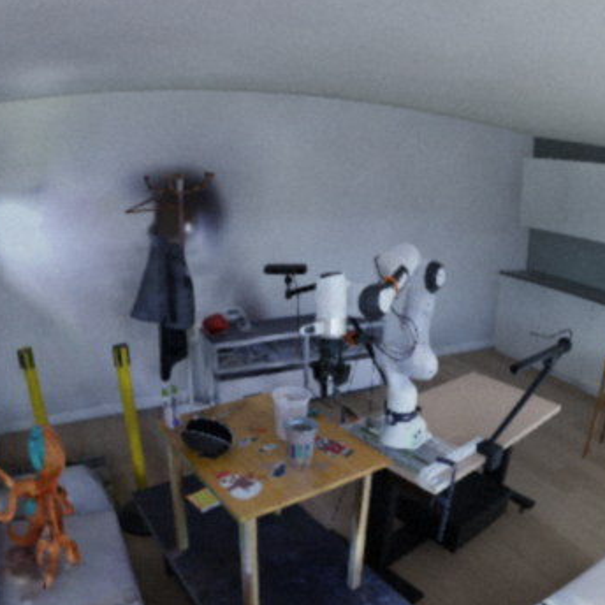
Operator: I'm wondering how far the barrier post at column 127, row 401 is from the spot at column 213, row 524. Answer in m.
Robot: ~0.79 metres
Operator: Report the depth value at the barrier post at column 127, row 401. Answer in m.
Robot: ~2.29 metres
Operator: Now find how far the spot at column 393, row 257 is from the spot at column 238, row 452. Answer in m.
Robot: ~0.77 metres
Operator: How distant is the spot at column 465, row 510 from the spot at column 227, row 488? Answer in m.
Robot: ~1.46 metres
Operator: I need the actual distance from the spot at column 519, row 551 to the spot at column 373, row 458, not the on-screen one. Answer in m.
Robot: ~1.47 metres
